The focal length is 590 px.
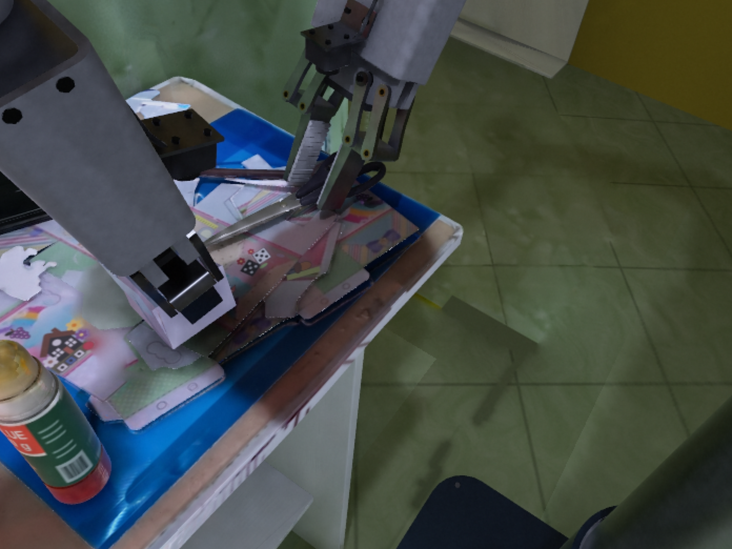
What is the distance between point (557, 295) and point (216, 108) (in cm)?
147.4

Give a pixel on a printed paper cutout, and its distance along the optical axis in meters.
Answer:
(286, 296), 0.432 meters

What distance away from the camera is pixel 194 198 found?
0.51 metres

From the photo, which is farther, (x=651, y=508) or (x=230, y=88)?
(x=230, y=88)

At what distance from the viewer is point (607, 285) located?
73.96 inches

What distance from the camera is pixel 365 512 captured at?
1371mm

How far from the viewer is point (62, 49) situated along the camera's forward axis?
181 millimetres

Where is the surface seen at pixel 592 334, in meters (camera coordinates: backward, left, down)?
(-1.742, -0.692, 0.185)

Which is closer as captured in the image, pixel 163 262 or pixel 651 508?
pixel 163 262

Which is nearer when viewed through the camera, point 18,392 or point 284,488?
point 18,392

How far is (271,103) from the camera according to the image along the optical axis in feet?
2.62

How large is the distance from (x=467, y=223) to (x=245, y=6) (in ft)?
4.74

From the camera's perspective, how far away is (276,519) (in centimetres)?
106.5

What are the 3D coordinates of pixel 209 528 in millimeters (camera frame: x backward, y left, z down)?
(-1051, 266, 438)

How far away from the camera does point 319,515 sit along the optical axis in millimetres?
1149

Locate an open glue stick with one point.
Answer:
(80, 473)

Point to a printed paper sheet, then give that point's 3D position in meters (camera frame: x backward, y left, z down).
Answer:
(46,316), at (-0.418, 0.213, 0.028)

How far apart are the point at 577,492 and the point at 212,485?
1298 millimetres

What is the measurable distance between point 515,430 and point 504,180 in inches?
40.74

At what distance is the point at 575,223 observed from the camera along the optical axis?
206.8 cm

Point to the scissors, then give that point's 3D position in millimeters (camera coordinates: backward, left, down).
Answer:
[251, 221], at (-463, 87, -41)
